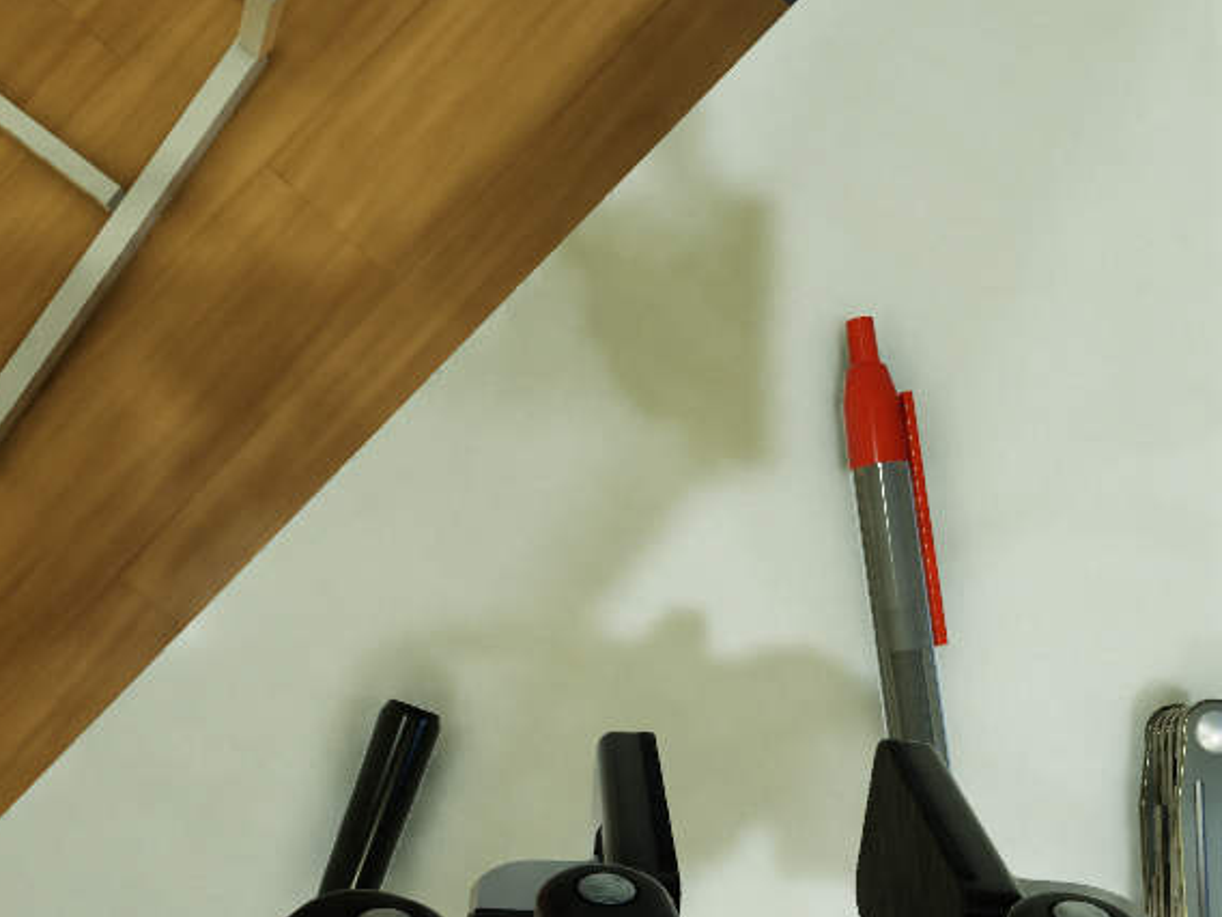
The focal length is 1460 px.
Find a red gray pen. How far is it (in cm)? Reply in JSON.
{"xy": [881, 498], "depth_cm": 24.7}
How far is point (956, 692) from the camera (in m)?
0.25
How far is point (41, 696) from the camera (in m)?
0.97
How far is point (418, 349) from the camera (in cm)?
99.6
